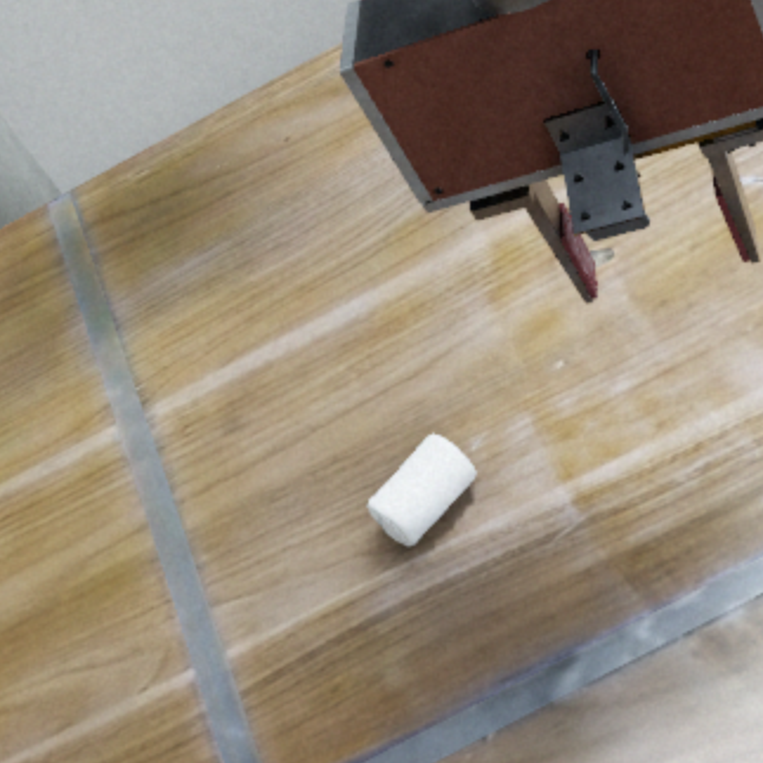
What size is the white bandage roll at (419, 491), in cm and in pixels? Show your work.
True span ≈ 5.6 cm
Opposite edges: (385, 531), (457, 449)
Apparent span = sqrt((457 - 385)^2 + (531 - 449)^2) = 109 px
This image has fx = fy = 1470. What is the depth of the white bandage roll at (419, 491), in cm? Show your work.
Depth = focal length * true span / apparent span = 1470 * 5.6 / 109 = 75.5 cm
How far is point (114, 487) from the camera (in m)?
0.858
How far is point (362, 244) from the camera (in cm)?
88.8
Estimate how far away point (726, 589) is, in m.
0.672
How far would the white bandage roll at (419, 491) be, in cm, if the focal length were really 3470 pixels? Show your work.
Depth = focal length * true span / apparent span = 3470 * 5.6 / 109 = 178.3 cm
